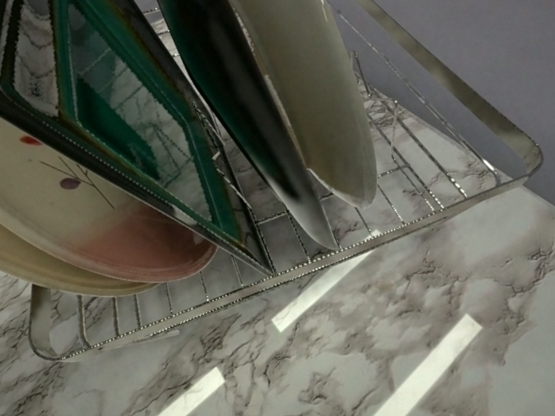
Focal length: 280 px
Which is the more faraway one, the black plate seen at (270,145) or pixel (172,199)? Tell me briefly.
Pixel (172,199) lies farther out.
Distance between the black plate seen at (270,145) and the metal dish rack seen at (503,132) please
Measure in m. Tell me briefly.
Estimated: 0.183 m.
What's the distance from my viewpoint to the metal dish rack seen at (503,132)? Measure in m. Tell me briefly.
I'd estimate 0.193 m.
